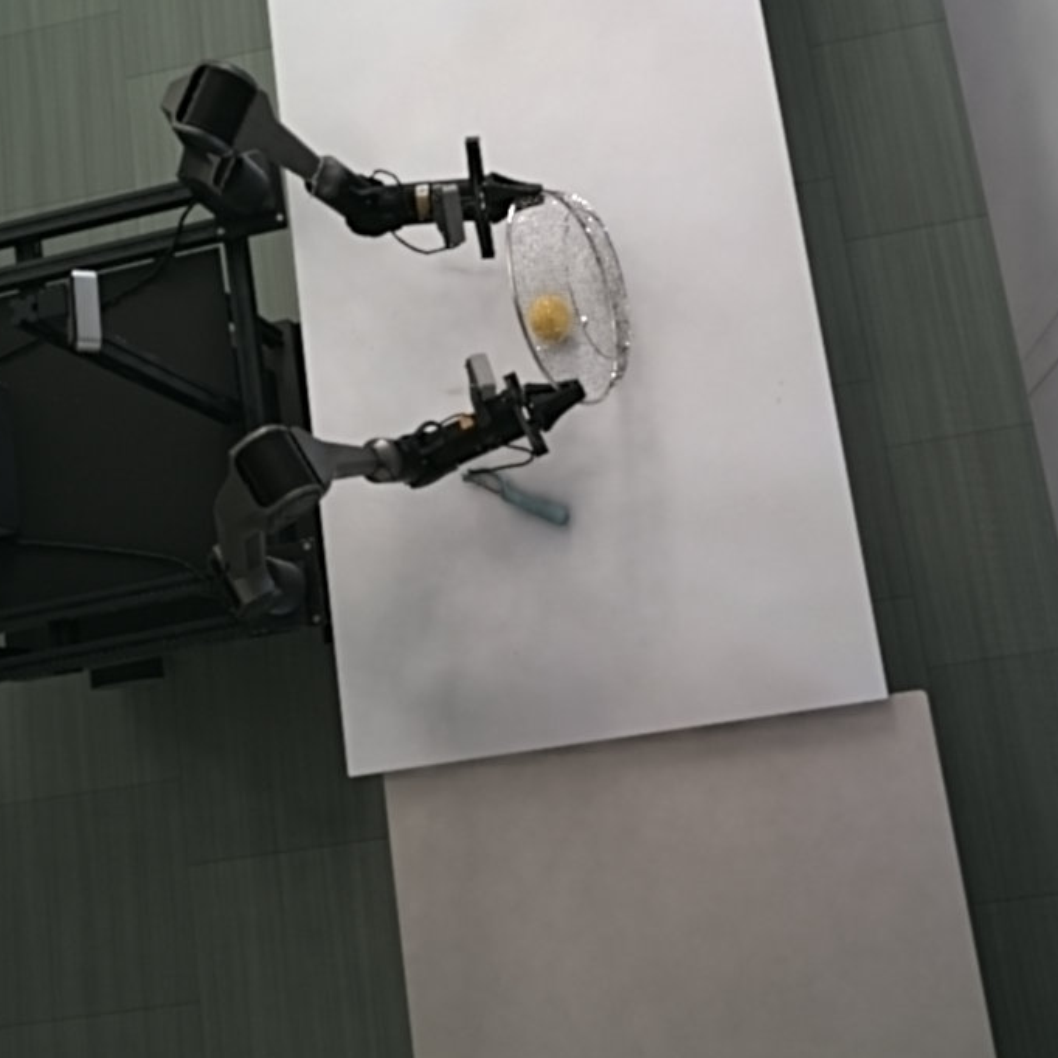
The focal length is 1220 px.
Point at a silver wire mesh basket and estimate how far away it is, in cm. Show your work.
Position in the image: (559, 194)
Edges: (568, 194), (612, 390)
Size in pixels = sqrt((612 - 568)^2 + (390 - 194)^2) = 201 px
Physical size: about 27.0 cm
Depth = focal length * physical size / size in pixels = 1220 * 27.0 / 201 = 163.9 cm
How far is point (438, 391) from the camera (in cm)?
176.0
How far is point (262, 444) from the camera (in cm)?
135.4
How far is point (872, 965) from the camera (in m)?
1.572
